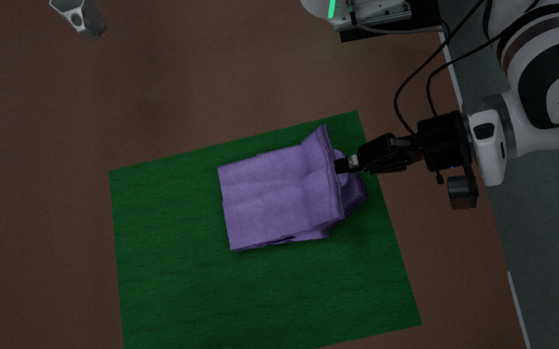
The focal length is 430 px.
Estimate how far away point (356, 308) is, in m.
0.649
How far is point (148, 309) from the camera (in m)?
0.685
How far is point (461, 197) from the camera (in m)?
0.524
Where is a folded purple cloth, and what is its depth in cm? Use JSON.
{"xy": [252, 187], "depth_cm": 70.8}
